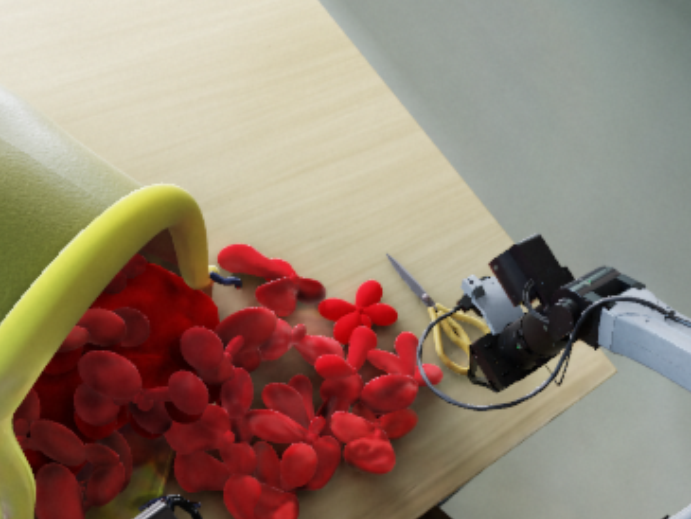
(1) What's the range from the camera to point (252,336)? Tell me briefly.
Solution: Around 1061 millimeters.
(2) Is the red petaled decoration @ (120,377) more than 700 millimeters from where the picture was taken?
Solution: yes
(3) Please report the distance between the lens and point (324,368). Tell me briefly.
Solution: Roughly 1097 millimeters.
(4) How far away from the viewer does point (508,375) sit? Tell me briefly.
Solution: Around 1035 millimeters.
(5) How distant is the red petaled decoration @ (120,377) from point (93,440)? Tell me briefly.
Solution: Roughly 134 millimeters in a straight line.
(6) From this vantage point, how far off is point (195,387)? Answer in a sentence.
Solution: It's about 951 millimeters away.
(7) Please report the distance between the lens and point (377,366). Answer in a sentence.
Solution: It's 1155 millimeters away.
(8) I'd like the distance from the camera to point (228,370). Tell me briefly.
Solution: About 1016 millimeters.
